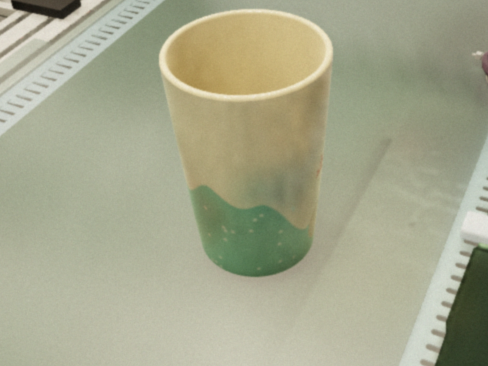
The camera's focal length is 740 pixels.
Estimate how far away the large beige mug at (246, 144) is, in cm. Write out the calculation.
True span ≈ 15.6 cm
Opposite edges: (246, 9), (246, 275)
Span in the image = 275 − 9 = 266 px
Distance from the camera = focal length × true span / span in the image = 740 × 15.6 / 266 = 43.4 cm
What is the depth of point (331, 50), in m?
0.386
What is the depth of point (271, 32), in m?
0.429
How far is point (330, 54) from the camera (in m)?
0.382
